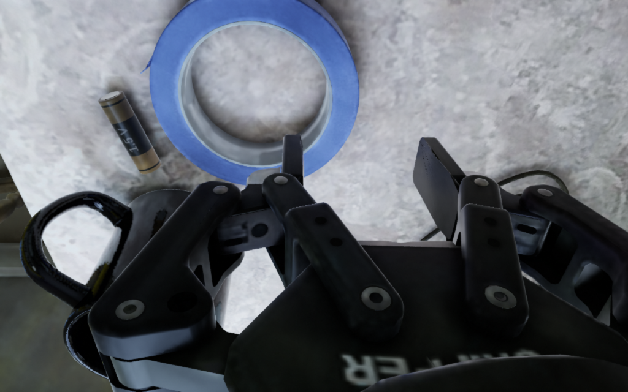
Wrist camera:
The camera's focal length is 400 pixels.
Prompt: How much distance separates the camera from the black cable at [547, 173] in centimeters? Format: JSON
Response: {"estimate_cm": 26.9}

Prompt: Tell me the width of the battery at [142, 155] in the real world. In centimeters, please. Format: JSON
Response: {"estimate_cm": 1.4}

